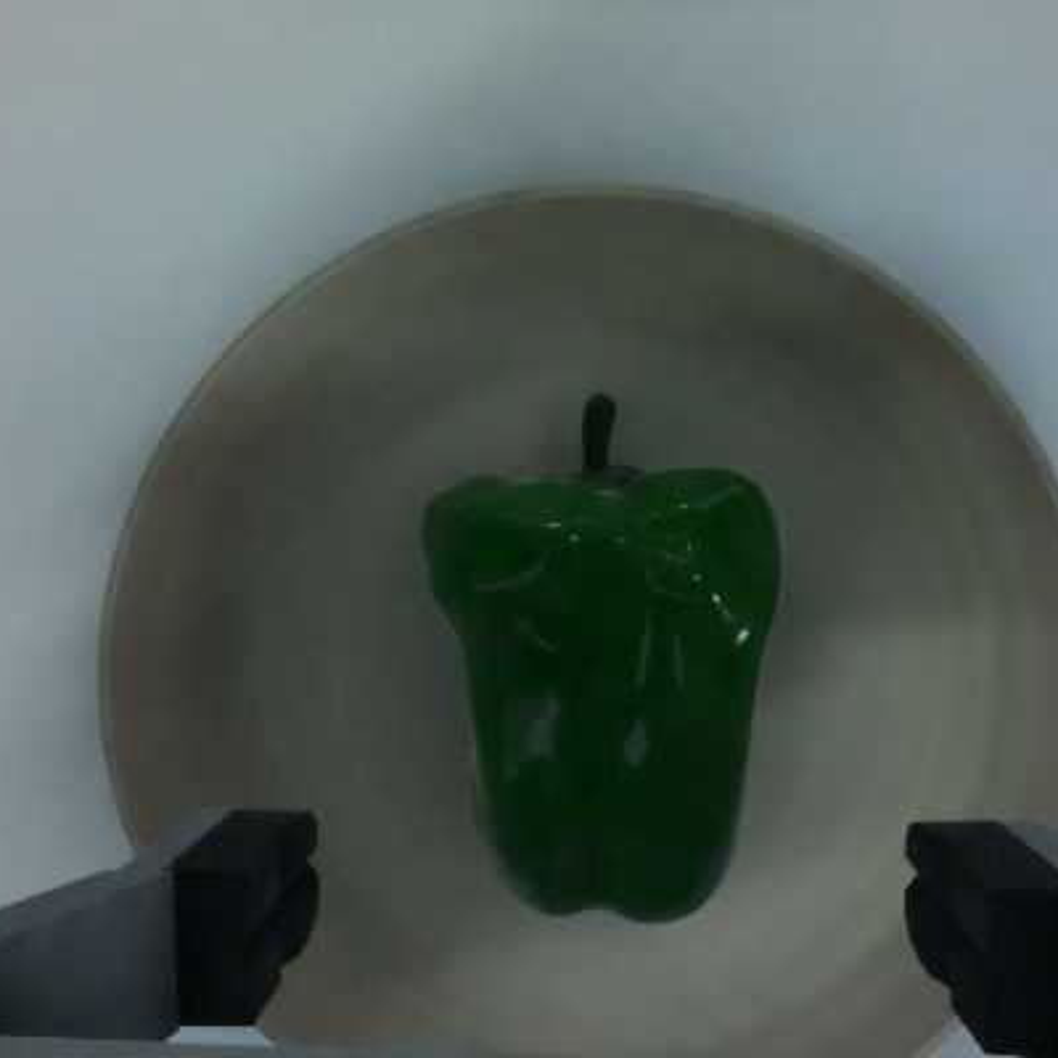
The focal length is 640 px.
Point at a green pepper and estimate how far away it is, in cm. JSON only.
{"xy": [585, 768], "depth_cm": 11.6}
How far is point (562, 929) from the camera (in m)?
0.17
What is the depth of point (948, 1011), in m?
0.15
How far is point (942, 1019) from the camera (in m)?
0.15
